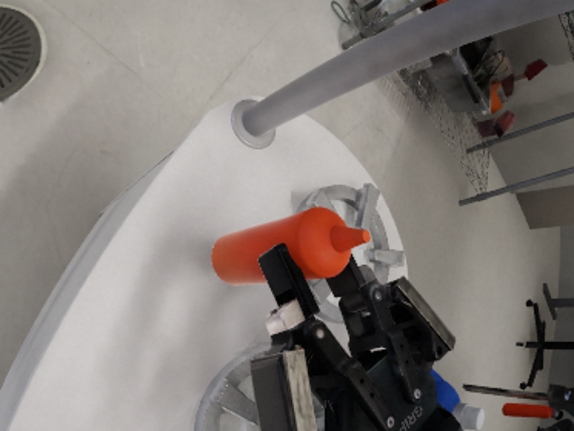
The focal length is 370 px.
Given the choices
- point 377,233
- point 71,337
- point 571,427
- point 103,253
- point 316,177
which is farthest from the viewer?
point 377,233

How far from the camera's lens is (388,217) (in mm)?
412

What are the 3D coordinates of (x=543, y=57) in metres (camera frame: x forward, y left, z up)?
(1.354, -1.173, 0.779)

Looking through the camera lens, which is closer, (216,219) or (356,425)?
(356,425)

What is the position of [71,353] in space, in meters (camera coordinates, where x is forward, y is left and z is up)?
(0.188, 0.131, -0.079)

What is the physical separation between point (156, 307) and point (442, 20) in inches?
9.39

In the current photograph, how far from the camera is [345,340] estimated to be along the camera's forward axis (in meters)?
0.338

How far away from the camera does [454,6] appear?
155 mm

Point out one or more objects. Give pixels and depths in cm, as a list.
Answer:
- orange-red sauce bottle (237, 257): 20.7 cm

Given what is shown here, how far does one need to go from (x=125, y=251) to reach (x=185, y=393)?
10.5cm

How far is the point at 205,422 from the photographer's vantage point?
223mm

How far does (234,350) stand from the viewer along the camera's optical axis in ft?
0.859

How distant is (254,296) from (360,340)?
0.110 metres

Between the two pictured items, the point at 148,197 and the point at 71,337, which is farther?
the point at 148,197

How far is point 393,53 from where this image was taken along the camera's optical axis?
189 millimetres

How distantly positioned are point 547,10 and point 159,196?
0.825 ft

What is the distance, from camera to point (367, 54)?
0.199 meters

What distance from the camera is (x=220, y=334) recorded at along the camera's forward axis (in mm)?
257
